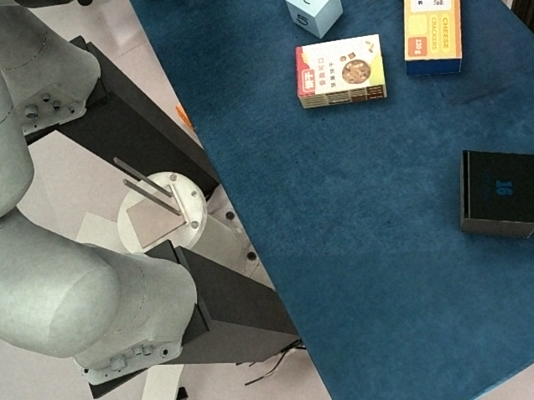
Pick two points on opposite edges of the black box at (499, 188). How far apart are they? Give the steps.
Actual size ~ 12.8 cm
Edge pixels: (499, 151), (499, 235)
Size in the image = 235 - 151 = 84 px
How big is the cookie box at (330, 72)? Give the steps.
Actual size ~ 14.8 cm
Edge pixels: (297, 77), (382, 65)
Size in the image = sqrt((382 - 297)**2 + (77 - 65)**2) = 86 px
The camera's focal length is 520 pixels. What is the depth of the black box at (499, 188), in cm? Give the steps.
Distance = focal length * actual size / size in the image = 520 * 12.8 / 84 = 79.2 cm
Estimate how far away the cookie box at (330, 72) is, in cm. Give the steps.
Distance = focal length * actual size / size in the image = 520 * 14.8 / 86 = 89.5 cm
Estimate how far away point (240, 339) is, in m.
1.064
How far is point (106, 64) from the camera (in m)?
1.100
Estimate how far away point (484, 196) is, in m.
0.732
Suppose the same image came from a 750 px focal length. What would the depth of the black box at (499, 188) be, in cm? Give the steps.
Distance = focal length * actual size / size in the image = 750 * 12.8 / 84 = 114.3 cm
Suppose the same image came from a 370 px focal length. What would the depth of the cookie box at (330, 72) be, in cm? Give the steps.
Distance = focal length * actual size / size in the image = 370 * 14.8 / 86 = 63.7 cm
